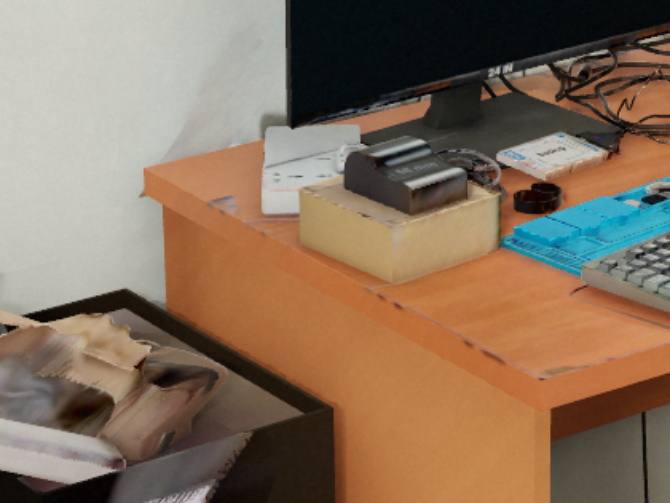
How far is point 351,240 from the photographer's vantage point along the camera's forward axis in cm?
288.4

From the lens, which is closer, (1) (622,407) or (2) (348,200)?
(2) (348,200)

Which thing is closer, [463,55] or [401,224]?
[401,224]

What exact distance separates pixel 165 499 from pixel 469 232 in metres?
0.386

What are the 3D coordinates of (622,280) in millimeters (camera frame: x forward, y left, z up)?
(2793, -264, -26)

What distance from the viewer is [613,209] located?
2985 mm

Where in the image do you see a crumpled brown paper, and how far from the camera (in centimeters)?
(136, 369), 284.4 centimeters

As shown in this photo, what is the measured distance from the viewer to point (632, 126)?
3210 mm

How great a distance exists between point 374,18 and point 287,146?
0.167 m

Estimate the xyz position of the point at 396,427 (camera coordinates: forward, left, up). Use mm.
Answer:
(2892, -58, -166)

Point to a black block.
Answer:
(393, 174)

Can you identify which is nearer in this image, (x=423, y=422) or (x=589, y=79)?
(x=423, y=422)

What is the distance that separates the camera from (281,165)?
3073 millimetres

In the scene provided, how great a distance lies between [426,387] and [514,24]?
0.511m

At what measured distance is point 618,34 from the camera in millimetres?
3275

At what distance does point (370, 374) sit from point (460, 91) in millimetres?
450

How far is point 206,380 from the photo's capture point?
2.858 metres

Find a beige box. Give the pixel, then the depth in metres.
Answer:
[391,248], 2.839 metres

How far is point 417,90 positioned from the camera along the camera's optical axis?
122.99 inches

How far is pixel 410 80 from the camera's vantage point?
3.117m
